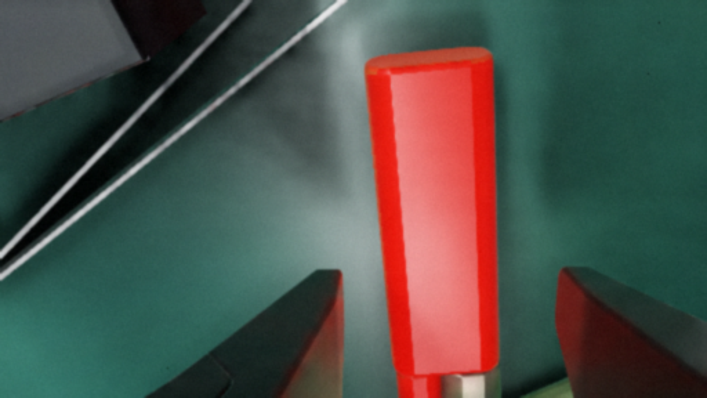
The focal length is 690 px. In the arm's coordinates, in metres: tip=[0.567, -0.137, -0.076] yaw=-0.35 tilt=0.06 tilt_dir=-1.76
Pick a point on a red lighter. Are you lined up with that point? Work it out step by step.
Red lighter: pixel (456, 274)
Going straight down, the gripper lands at: (441, 263)
Offset right in the image ≈ 0.003 m
Offset up in the image ≈ -0.002 m
Image right, in the arm's axes = (cos(yaw), sin(yaw)) = (cos(-0.35), sin(-0.35)) = (0.939, -0.343)
Image up, in the arm's axes = (-sin(yaw), cos(yaw)) = (0.343, 0.939)
Move = offset right × image right + offset up × image up = 0.003 × (0.939, -0.343) + (-0.002) × (0.343, 0.939) = (0.002, -0.003) m
Goal = tip + move = (0.567, -0.137) + (0.002, -0.003) = (0.569, -0.140) m
Distance to move = √(0.002² + (-0.003)²) = 0.004 m
Lined up (within 0.02 m)? 0.004 < 0.02, so yes
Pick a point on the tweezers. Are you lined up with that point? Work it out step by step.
Tweezers: pixel (195, 120)
Going straight down, the gripper lands at: (441, 263)
Offset right in the image ≈ -0.041 m
Offset up in the image ≈ 0.027 m
Image right, in the arm's axes = (cos(yaw), sin(yaw)) = (cos(-0.35), sin(-0.35)) = (0.939, -0.343)
Image up, in the arm's axes = (-sin(yaw), cos(yaw)) = (0.343, 0.939)
Move = offset right × image right + offset up × image up = -0.041 × (0.939, -0.343) + 0.027 × (0.343, 0.939) = (-0.029, 0.039) m
Goal = tip + move = (0.567, -0.137) + (-0.029, 0.039) = (0.538, -0.098) m
Distance to move = √((-0.029)² + 0.039²) = 0.049 m
Lined up (within 0.02 m)? 0.049 ≥ 0.02, so no
